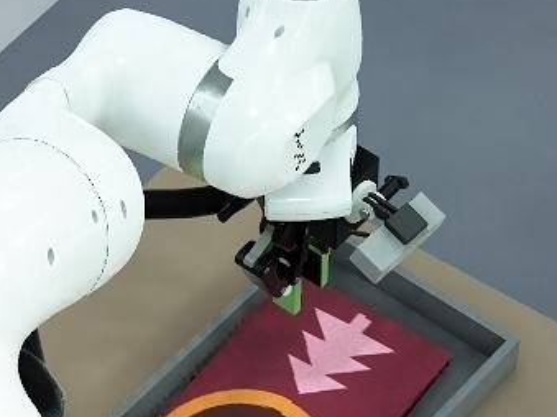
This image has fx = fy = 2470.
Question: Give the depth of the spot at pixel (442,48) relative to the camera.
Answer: About 3.6 metres

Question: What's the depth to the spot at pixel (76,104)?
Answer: About 1.7 metres

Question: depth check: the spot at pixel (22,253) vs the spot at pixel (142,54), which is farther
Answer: The spot at pixel (142,54)

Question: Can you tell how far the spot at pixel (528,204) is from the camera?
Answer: About 3.4 metres

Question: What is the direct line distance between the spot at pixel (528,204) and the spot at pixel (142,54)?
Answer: About 1.7 metres

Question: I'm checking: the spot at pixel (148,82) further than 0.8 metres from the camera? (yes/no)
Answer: Yes

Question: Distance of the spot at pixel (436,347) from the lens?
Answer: About 2.0 metres

